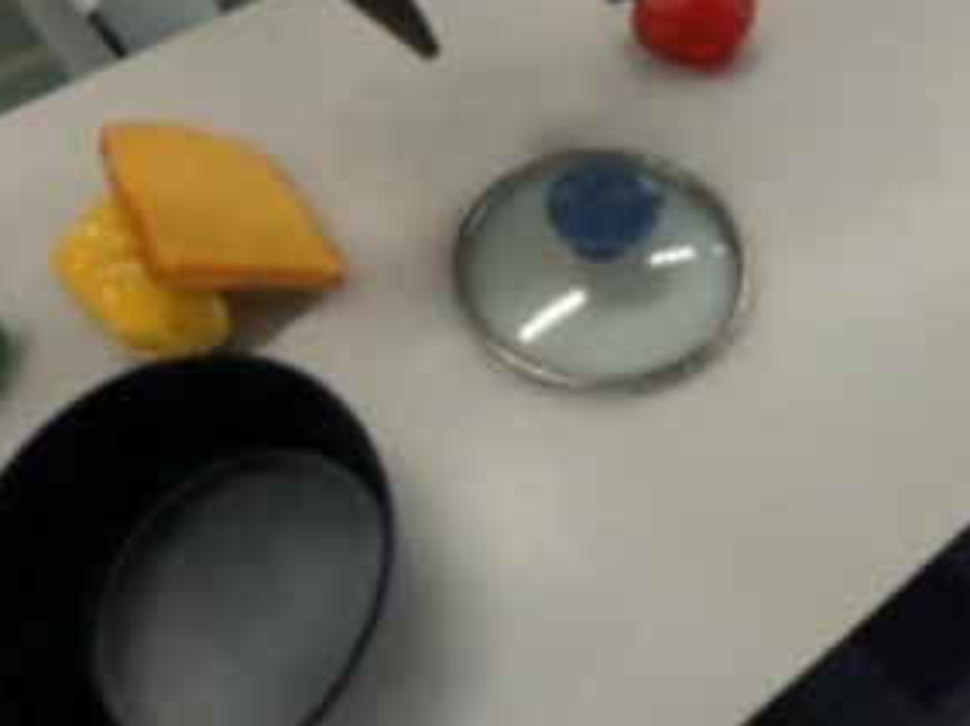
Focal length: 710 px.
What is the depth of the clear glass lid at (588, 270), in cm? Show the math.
True span ≈ 17.0 cm
Endpoints: (452, 270), (750, 270)
Span in pixels = 750 − 452 = 298 px
Distance from the camera = focal length × true span ÷ span in pixels = 710 × 17.0 ÷ 298 = 40.5 cm
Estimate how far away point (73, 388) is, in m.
0.409
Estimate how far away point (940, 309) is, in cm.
39.3
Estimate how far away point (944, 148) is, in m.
0.450
